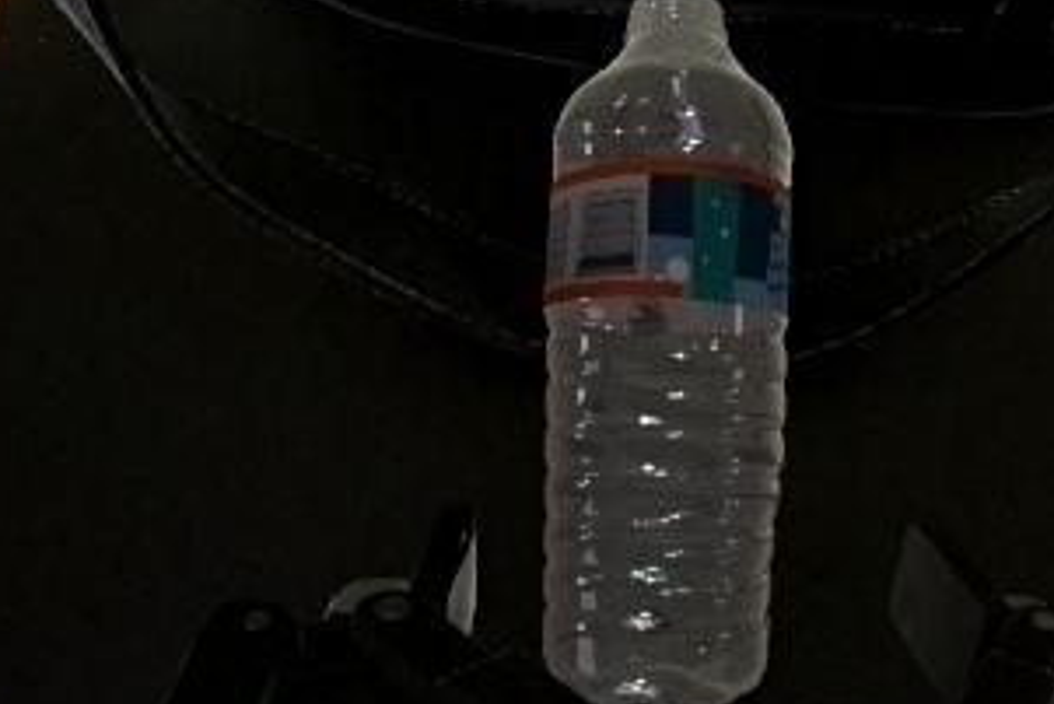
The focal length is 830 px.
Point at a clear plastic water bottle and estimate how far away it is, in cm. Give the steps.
Location: (695, 141)
Opposite edges: (546, 346), (784, 353)
Size in the image = sqrt((784 - 546)^2 + (353 - 346)^2) = 238 px
Actual size: about 5.9 cm
Depth = focal length * actual size / size in the image = 830 * 5.9 / 238 = 20.6 cm
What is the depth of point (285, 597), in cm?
24.5
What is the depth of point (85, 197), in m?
0.262
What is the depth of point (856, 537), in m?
0.250
